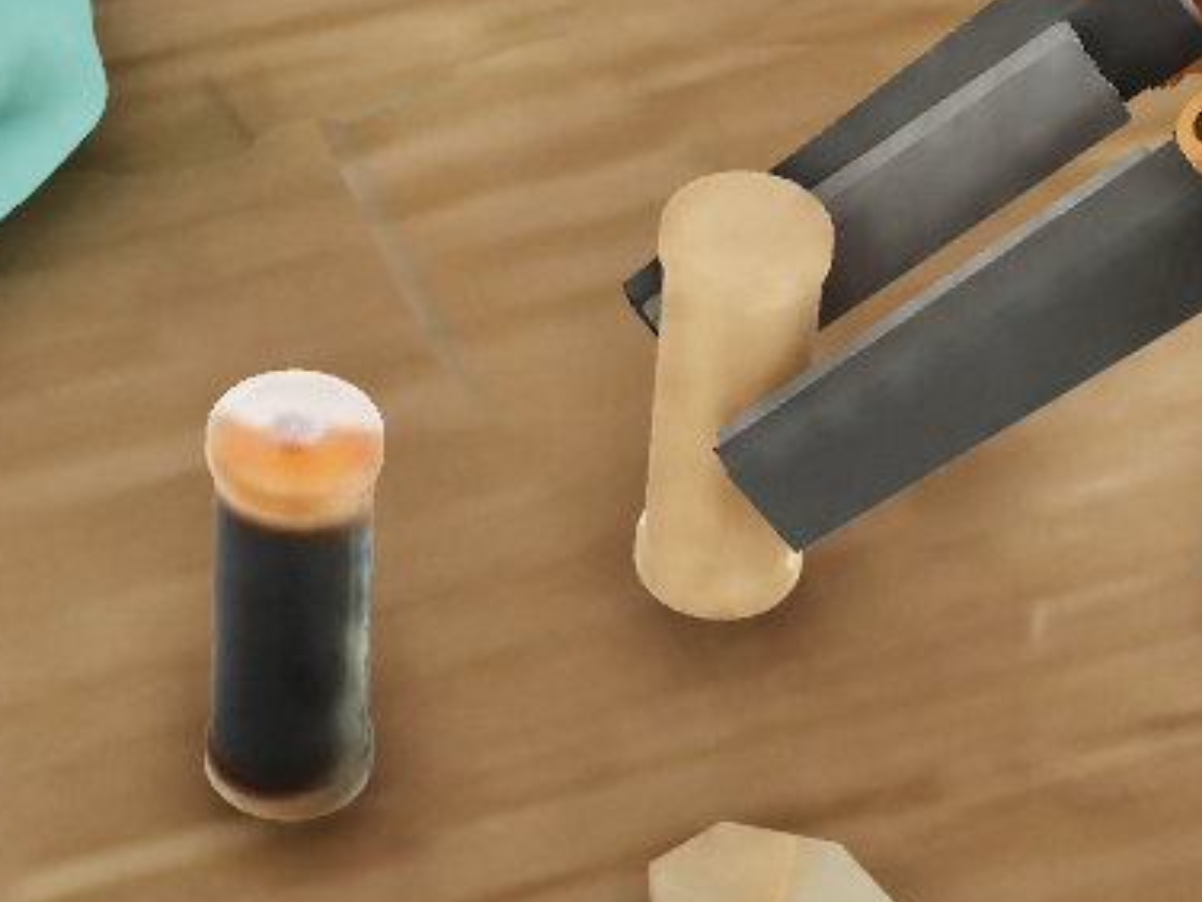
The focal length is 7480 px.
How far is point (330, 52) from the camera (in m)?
1.014
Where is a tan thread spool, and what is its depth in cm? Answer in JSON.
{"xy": [720, 545], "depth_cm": 92.1}
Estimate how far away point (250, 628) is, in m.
0.893
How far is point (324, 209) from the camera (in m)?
0.993
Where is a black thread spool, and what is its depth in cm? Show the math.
Position in the image: (292, 474)
Edges: (214, 595), (370, 597)
Apparent size = sqrt((370 - 214)**2 + (597 - 595)**2) = 156 px
True size ~ 1.9 cm
Distance from the camera = focal length * true size / apparent size = 7480 * 1.9 / 156 = 91.1 cm
